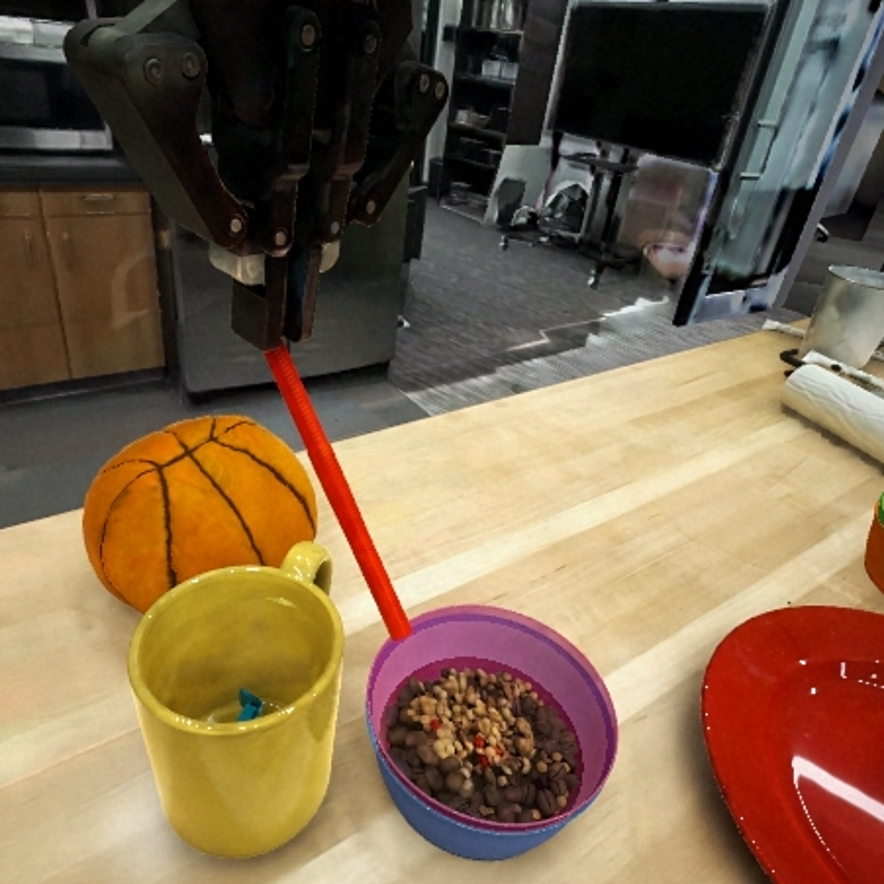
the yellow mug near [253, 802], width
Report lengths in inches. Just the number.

3.1

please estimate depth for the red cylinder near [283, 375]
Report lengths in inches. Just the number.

9.7

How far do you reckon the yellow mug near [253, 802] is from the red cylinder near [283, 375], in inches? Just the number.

6.9

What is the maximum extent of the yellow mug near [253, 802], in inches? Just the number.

4.9

